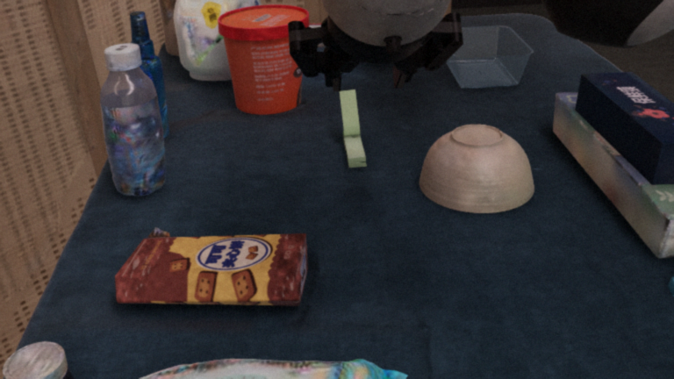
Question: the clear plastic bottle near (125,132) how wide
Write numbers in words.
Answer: Fifty-seven millimetres.

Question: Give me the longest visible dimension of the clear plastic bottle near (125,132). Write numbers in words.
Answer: One hundred twenty-nine millimetres.

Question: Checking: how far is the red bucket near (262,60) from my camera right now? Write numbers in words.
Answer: Eight hundred sixteen millimetres.

